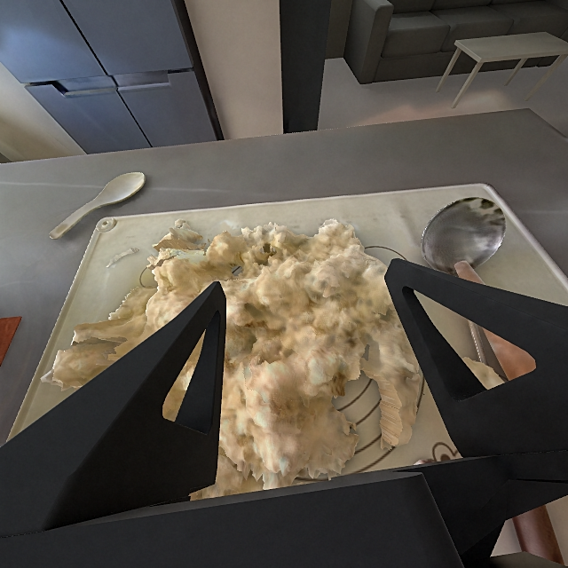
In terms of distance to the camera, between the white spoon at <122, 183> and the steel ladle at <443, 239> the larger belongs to the white spoon.
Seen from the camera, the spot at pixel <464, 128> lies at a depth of 41.7 cm.
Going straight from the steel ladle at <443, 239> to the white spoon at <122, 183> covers 57.5 cm.
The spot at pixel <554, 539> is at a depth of 15.2 cm.
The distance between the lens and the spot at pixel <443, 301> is 7.0 cm.
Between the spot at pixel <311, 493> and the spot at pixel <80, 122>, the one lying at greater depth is the spot at pixel <80, 122>.
